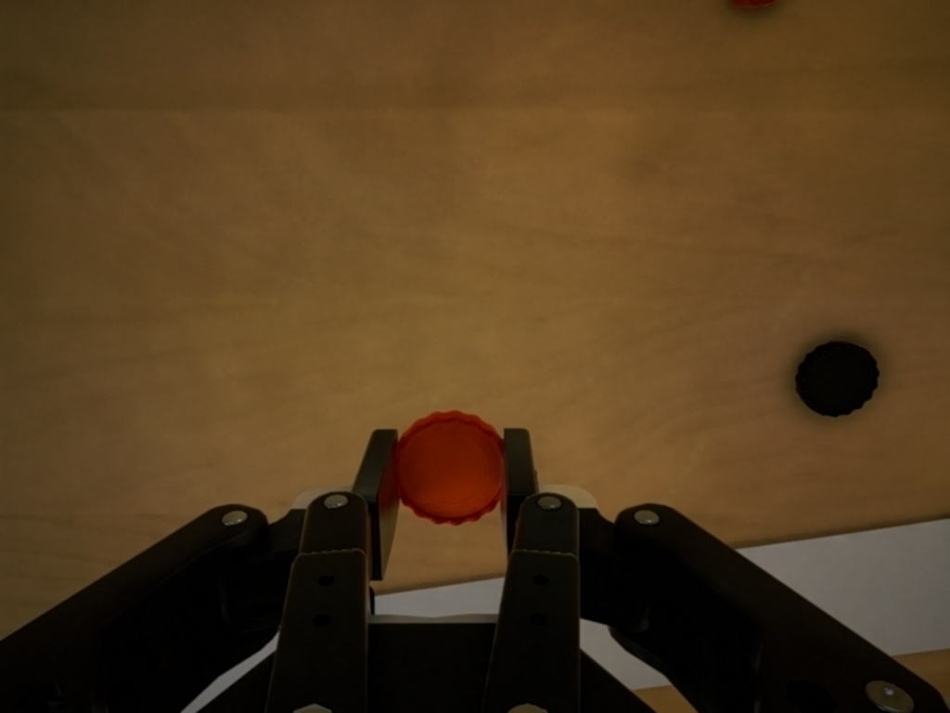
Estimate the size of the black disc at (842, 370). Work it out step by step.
Physical size: about 3.1 cm
Edge pixels: (813, 411), (860, 346)
Size in the image = sqrt((860 - 813)^2 + (411 - 346)^2) = 80 px
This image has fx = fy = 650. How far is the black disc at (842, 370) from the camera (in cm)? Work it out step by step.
Distance = focal length * physical size / size in the image = 650 * 3.1 / 80 = 25.2 cm
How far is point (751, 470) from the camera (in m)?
0.281
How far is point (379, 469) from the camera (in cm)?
14.9
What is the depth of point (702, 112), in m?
0.238
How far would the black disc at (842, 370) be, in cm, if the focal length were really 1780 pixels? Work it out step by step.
Distance = focal length * physical size / size in the image = 1780 * 3.1 / 80 = 69.0 cm
